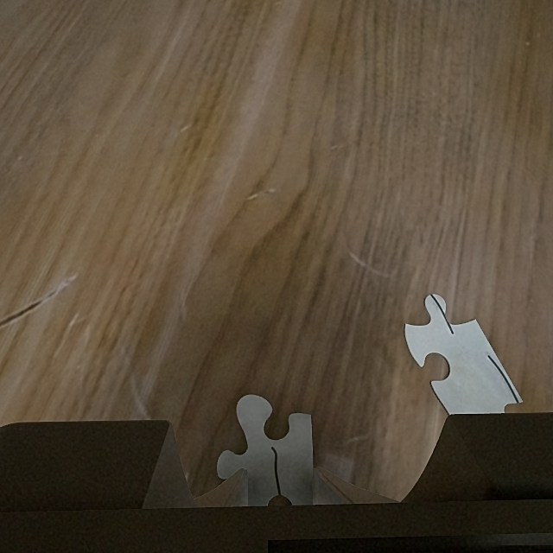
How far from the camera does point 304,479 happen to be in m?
0.153

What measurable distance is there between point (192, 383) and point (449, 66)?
20.8 cm

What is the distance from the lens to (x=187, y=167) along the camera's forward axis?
0.682 feet

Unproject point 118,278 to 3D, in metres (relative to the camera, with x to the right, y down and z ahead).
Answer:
(-0.066, 0.001, 0.185)

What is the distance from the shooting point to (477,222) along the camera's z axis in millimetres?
198

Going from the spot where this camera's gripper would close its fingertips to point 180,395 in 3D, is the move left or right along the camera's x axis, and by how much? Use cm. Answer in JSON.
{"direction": "left", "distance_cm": 3.7}

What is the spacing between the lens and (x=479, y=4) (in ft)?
0.839

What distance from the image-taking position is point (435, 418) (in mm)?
164

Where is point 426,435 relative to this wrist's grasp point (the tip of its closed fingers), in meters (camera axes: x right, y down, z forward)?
(0.054, -0.011, 0.011)

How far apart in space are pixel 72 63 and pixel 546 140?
24.6 cm

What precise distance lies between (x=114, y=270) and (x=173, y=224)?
3.2cm

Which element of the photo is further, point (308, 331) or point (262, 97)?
point (262, 97)

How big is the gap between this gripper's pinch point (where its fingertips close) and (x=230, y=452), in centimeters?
1.9

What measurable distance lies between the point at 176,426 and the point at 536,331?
5.75 inches

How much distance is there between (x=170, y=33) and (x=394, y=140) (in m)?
0.137

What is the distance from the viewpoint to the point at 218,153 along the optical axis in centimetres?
21.1

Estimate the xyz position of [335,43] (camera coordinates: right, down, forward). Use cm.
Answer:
(3.2, -12.8, 24.2)

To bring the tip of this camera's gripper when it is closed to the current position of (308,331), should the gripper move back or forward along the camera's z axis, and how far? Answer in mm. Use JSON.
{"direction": "forward", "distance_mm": 26}

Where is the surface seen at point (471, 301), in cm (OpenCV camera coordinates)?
(8.1, 1.1, 18.3)

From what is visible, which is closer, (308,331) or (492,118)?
(308,331)

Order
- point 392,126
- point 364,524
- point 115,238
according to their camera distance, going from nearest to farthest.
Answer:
point 364,524 < point 115,238 < point 392,126

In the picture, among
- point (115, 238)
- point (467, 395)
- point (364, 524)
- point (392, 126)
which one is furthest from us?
point (392, 126)

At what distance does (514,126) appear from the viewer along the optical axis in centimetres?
22.0

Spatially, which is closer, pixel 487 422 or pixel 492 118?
pixel 487 422

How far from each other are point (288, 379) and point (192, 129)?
13.0 centimetres

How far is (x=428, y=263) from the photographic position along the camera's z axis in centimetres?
18.9

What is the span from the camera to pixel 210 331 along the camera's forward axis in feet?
0.578
